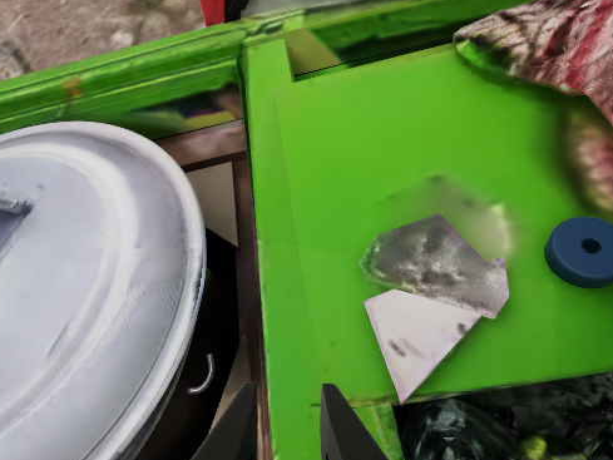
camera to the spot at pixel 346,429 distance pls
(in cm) 8.2
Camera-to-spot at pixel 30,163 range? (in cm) 26.6
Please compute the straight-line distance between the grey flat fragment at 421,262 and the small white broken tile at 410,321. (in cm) 3.1
